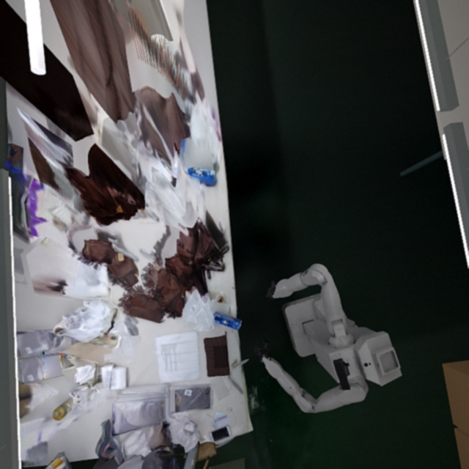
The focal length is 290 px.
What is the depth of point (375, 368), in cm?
170.4
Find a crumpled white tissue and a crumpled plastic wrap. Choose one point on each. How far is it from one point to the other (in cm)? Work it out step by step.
Crumpled white tissue: at (76, 371), depth ~ 211.7 cm
Crumpled plastic wrap: at (181, 421), depth ~ 212.5 cm
Offset across the image ~ 85.8 cm
Depth offset = 212.5 - 211.7 = 0.8 cm
Distance = sqrt(offset across the image**2 + depth offset**2) = sqrt(85.8**2 + 0.8**2) = 85.8 cm
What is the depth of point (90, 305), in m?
2.177
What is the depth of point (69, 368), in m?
2.119
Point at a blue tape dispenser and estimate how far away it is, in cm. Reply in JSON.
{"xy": [237, 324], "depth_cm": 219.2}
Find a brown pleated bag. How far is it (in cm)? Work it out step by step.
Pixel: (212, 349)
Opposite edges: (206, 366), (245, 362)
Size in the image = sqrt((245 - 206)**2 + (366 - 362)**2) = 39 px
Real size ~ 30.0 cm
Depth = focal length * real size / size in the image = 290 * 30.0 / 39 = 223.1 cm
